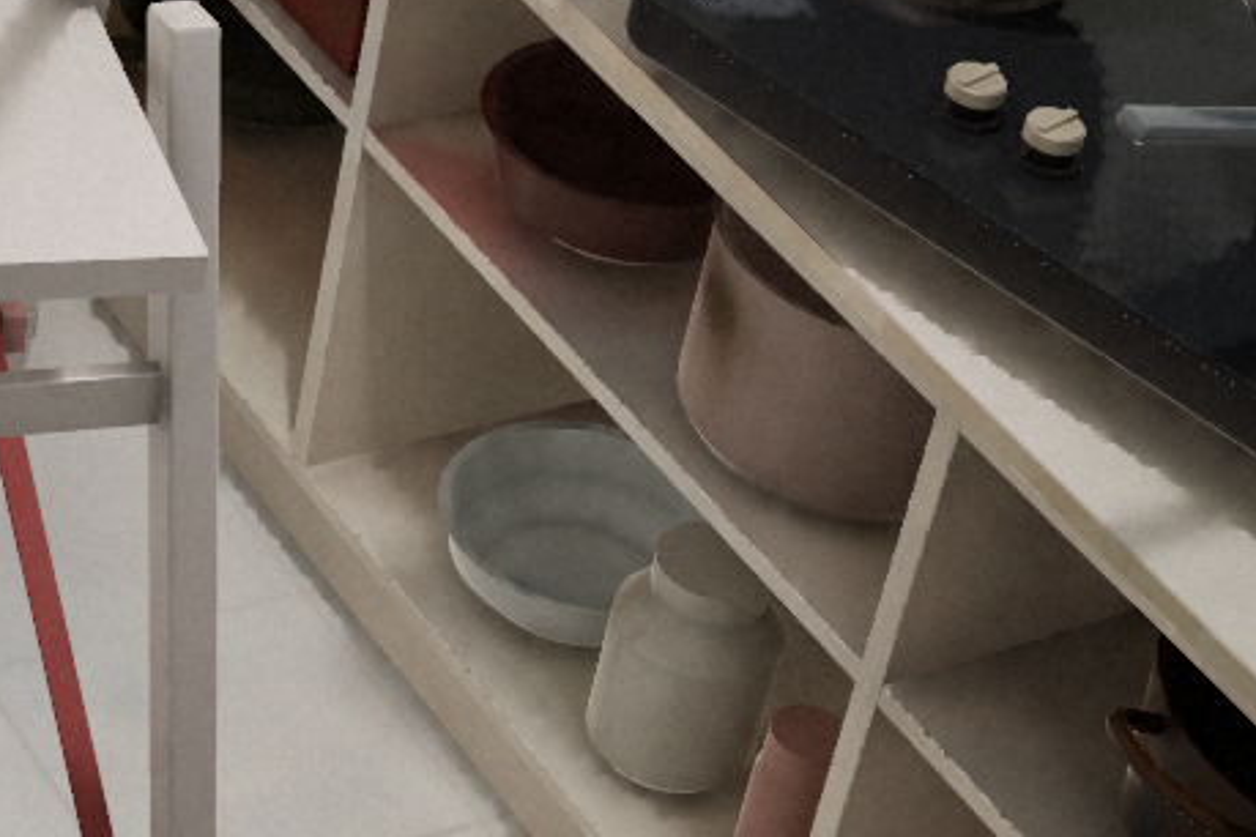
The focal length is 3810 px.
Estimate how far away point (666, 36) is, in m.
2.509
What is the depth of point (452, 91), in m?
3.030
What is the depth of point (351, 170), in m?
3.030
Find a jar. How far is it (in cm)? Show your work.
Pixel: (658, 737)
Edges: (599, 661), (766, 709)
Size in the image = √((766 − 599)² + (709 − 661)²) = 174 px
Actual size ≈ 13.3 cm
Depth = focal length × actual size ÷ size in the image = 3810 × 13.3 ÷ 174 = 291.2 cm
